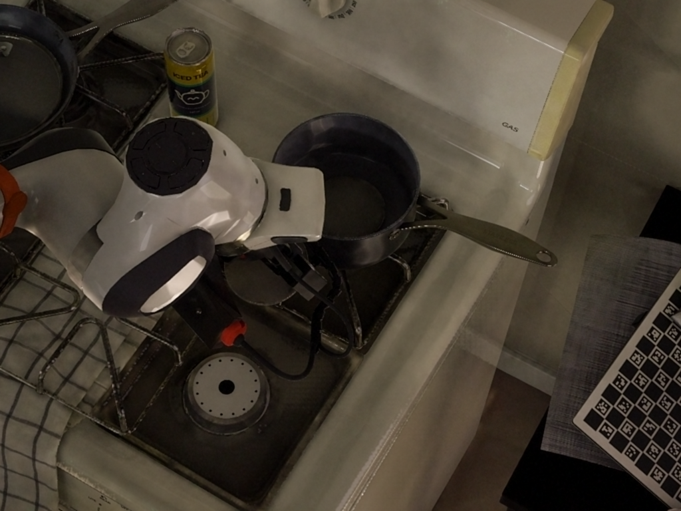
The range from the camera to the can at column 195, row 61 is 1.62 meters.
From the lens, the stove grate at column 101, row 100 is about 1.72 meters away.
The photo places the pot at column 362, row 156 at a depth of 1.68 meters.
